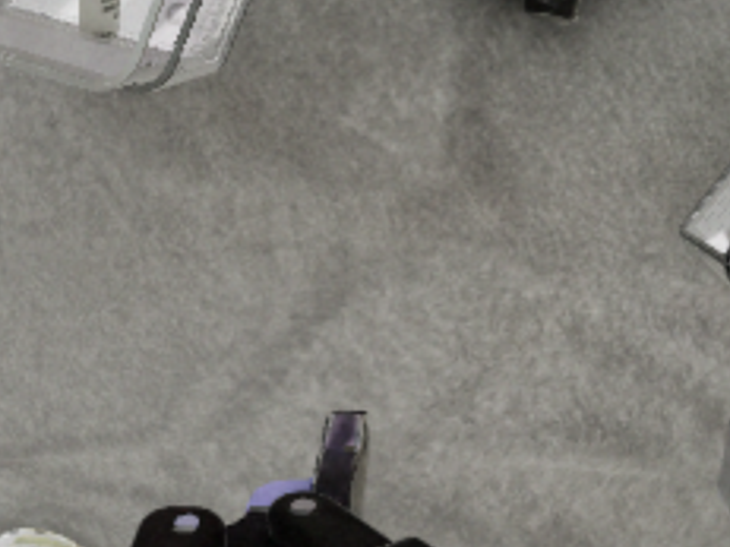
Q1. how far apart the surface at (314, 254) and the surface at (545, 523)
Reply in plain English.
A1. Straight line: 14.5 cm.

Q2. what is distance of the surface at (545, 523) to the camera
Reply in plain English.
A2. The camera is 27.2 cm from the surface at (545, 523).

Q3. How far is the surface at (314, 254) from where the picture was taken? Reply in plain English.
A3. Depth: 25.7 cm.

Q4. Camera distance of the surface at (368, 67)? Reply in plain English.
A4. Looks like 24.3 cm.

